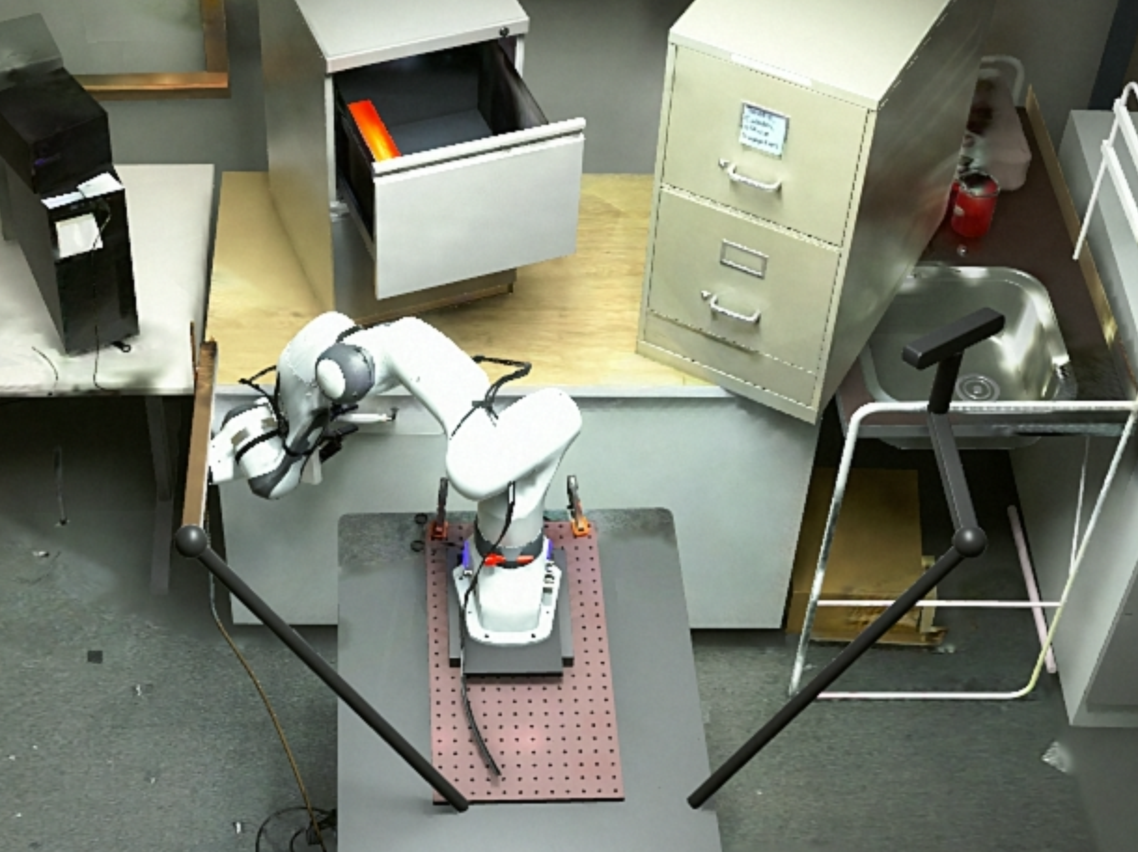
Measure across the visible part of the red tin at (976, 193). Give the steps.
Physical size ≈ 13.7 cm
Opposite edges: (969, 236), (981, 171)
Size in the image = √((981 − 969)² + (236 − 171)²) = 66 px
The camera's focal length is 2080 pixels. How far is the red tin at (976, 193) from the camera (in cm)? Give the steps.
Distance = focal length × physical size ÷ size in the image = 2080 × 13.7 ÷ 66 = 431.8 cm
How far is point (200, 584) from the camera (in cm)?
479.4
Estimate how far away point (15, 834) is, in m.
4.322
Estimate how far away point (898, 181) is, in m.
3.787
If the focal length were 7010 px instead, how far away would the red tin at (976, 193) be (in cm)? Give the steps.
Distance = focal length × physical size ÷ size in the image = 7010 × 13.7 ÷ 66 = 1455.1 cm
